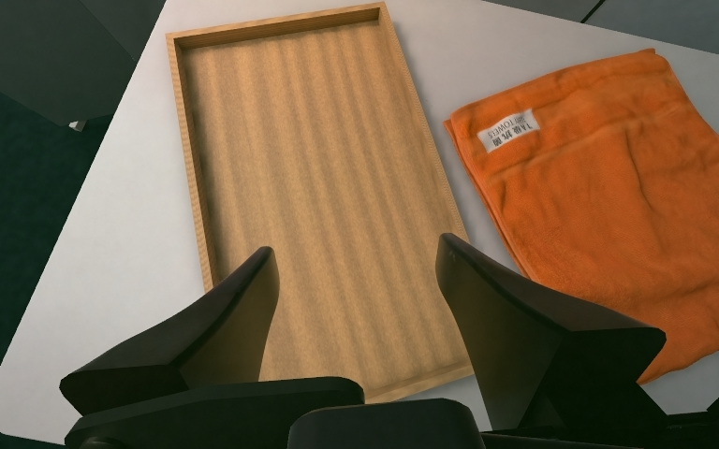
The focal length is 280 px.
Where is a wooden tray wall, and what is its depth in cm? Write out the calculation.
Position in the image: (334, 21)
Endpoints: (176, 41), (378, 11)
Apparent size = sqrt((378 - 176)^2 + (41 - 11)^2) = 204 px
Physical size: about 24.3 cm
Distance from the camera = focal length * physical size / apparent size = 280 * 24.3 / 204 = 33.4 cm
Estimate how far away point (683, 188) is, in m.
0.333
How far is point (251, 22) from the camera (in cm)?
32.8
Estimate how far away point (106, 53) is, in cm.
87.1
